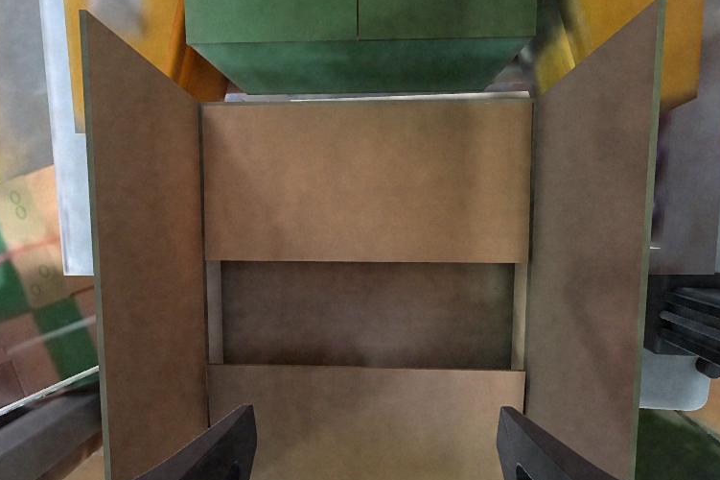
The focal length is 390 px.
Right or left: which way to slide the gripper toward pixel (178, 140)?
left
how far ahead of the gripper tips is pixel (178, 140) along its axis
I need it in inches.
4.3
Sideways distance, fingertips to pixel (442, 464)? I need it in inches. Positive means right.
1.6
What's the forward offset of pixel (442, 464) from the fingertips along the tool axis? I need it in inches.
3.2
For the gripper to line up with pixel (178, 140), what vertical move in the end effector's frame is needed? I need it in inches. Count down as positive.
-2.8
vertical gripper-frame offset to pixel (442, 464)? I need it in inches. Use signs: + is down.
4.2
